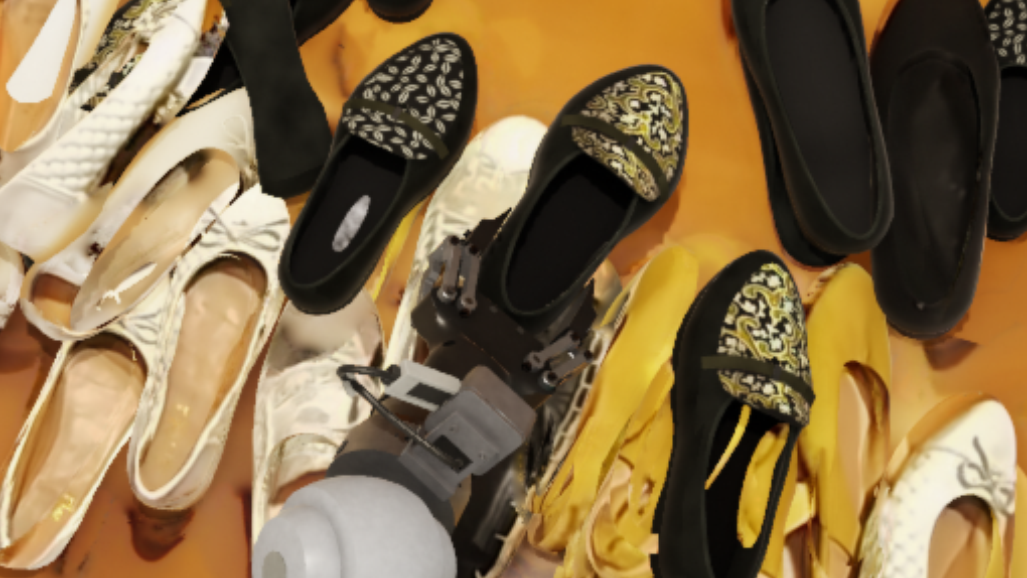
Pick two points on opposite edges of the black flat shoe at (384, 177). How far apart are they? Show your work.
Actual size ≈ 7.2 cm
Opposite edges: (334, 139), (419, 203)
Size in the image = √((419 − 334)² + (203 − 139)²) = 106 px
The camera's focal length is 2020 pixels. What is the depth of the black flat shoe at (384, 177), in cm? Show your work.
Distance = focal length × actual size ÷ size in the image = 2020 × 7.2 ÷ 106 = 137.2 cm
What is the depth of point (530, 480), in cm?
133.4
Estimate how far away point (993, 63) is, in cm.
135.1
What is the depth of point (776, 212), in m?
1.368
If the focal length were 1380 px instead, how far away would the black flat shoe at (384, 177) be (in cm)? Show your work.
Distance = focal length × actual size ÷ size in the image = 1380 × 7.2 ÷ 106 = 93.7 cm
